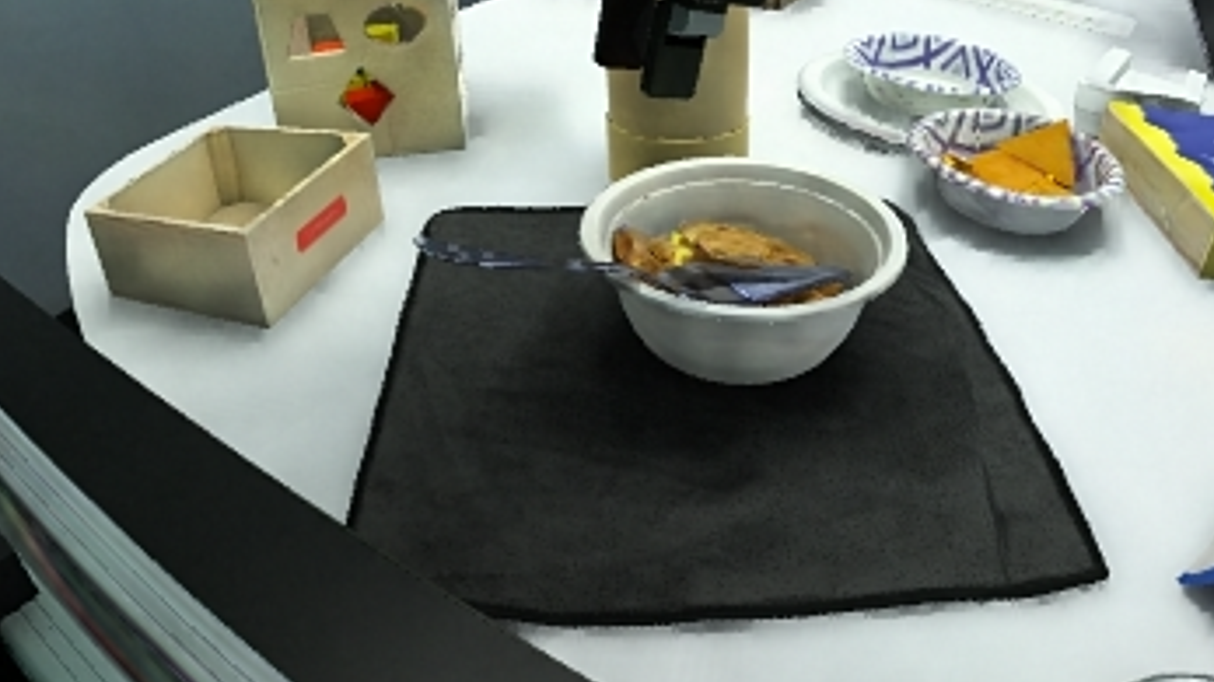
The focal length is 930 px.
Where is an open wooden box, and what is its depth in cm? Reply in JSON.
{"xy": [320, 201], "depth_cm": 53.1}
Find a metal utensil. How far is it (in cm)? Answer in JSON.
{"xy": [701, 288], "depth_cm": 40.8}
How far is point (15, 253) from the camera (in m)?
1.743
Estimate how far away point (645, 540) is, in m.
0.352
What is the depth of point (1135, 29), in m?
0.879
